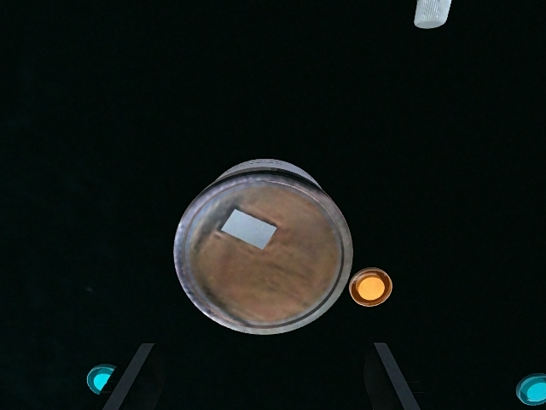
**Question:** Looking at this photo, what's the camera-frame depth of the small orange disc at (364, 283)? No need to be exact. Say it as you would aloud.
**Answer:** nineteen centimetres

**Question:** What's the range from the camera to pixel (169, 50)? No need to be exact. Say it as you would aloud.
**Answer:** sixteen centimetres

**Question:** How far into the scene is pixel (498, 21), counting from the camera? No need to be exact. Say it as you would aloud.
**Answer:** sixteen centimetres

